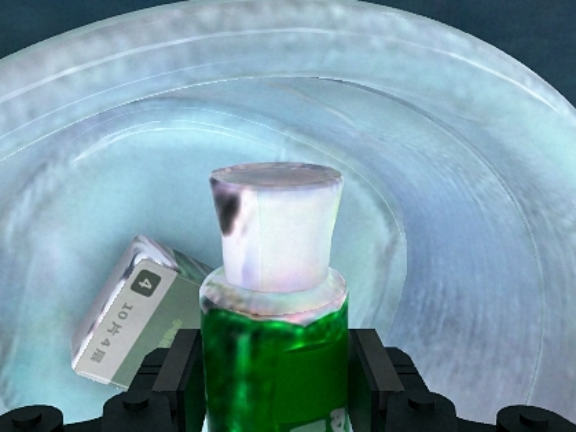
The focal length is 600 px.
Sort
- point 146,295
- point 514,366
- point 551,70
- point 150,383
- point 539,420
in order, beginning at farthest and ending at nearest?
point 551,70, point 514,366, point 146,295, point 150,383, point 539,420

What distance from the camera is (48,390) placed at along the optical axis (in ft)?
0.757

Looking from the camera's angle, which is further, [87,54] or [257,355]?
[257,355]

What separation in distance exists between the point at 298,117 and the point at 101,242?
0.084m

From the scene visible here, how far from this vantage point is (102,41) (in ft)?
0.353

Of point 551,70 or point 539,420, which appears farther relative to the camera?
point 551,70

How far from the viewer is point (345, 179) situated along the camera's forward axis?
242 millimetres

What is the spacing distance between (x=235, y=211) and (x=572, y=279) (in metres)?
0.120

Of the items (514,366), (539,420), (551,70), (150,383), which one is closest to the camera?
(539,420)

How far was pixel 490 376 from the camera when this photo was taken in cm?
24.2

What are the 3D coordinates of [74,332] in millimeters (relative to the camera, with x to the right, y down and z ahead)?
(-81, 44, 225)

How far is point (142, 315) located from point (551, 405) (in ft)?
0.492

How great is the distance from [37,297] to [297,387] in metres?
0.122

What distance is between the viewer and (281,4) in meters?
0.117

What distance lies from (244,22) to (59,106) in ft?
0.124

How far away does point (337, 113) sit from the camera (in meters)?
0.199

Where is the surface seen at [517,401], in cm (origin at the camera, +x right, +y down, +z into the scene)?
(8.7, 7.0, 23.2)

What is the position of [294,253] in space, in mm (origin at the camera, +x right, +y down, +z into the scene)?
(1, 8, 134)

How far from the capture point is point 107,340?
0.685ft

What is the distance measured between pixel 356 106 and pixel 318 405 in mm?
90

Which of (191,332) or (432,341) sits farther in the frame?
(432,341)

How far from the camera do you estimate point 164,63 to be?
112mm

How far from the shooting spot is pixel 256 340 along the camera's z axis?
134mm
